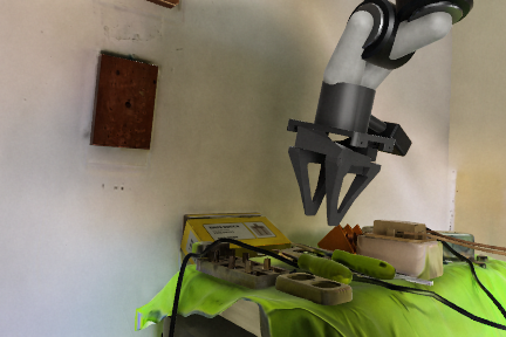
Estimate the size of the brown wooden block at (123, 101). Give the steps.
Real size ≈ 13.4 cm
Opposite edges: (119, 147), (128, 59)
Size in the image = √((128 - 119)² + (147 - 59)²) = 88 px
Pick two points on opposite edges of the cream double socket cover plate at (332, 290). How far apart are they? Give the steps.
Real size ≈ 8.7 cm
Opposite edges: (276, 278), (351, 299)
Size in the image = √((351 - 276)² + (299 - 278)²) = 78 px
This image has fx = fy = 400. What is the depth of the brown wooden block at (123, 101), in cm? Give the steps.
Depth = focal length × real size / size in the image = 400 × 13.4 / 88 = 60.9 cm
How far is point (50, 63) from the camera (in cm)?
55.3
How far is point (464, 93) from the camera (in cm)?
122.7
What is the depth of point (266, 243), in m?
0.670
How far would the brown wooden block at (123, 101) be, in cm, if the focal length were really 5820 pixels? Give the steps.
Depth = focal length × real size / size in the image = 5820 × 13.4 / 88 = 886.2 cm
